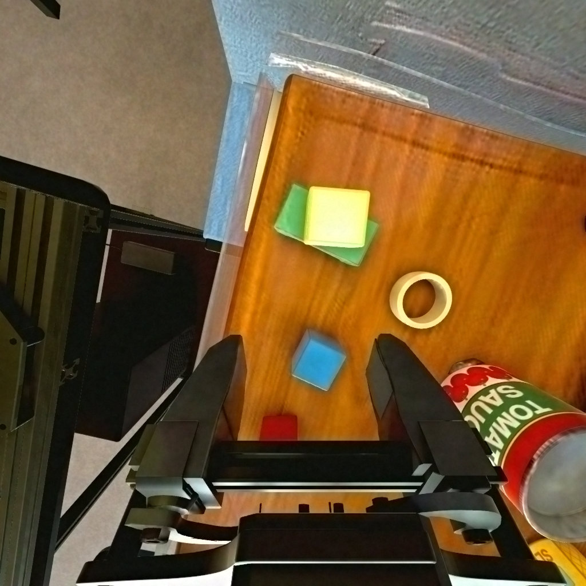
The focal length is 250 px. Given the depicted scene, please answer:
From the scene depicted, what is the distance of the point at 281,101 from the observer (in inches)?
6.95

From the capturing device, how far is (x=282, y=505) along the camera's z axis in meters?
0.227

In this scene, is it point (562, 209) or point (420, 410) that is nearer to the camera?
point (420, 410)

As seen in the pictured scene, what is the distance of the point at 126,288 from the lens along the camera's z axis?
0.720 metres

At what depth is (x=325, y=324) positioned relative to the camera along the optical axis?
19.9 cm

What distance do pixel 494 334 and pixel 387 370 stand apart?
17.6 cm

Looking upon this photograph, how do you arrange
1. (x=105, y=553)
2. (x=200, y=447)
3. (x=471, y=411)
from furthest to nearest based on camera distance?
(x=105, y=553)
(x=471, y=411)
(x=200, y=447)

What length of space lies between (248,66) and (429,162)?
1.141 feet

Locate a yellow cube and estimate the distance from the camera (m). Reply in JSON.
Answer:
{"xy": [331, 212], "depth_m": 0.128}

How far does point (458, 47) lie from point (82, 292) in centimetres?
45.1

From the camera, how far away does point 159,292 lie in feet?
2.367

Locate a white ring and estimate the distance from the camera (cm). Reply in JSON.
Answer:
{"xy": [433, 317], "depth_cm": 18.6}

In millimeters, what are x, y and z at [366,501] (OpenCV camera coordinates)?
(67, 189, 226)

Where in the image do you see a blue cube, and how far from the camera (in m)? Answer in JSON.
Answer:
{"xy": [320, 360], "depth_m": 0.173}

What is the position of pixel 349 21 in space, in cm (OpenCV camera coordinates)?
(6.1, -29.3, 26.8)

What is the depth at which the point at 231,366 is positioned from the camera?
0.085 metres

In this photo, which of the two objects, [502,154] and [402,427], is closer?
[402,427]

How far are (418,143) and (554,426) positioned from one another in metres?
0.190

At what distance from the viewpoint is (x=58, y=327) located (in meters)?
0.205

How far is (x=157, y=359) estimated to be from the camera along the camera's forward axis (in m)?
0.536
